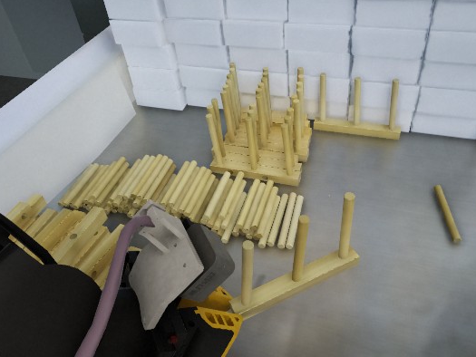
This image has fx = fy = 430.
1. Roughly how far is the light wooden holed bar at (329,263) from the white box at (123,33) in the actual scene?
Around 51.3 centimeters, point to point.
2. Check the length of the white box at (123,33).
close to 9.2 centimeters
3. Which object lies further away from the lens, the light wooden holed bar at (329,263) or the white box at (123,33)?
The white box is more distant.
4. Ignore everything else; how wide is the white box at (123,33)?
4.2 centimeters, roughly.
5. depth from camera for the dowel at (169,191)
I'd say 56.7 centimeters.
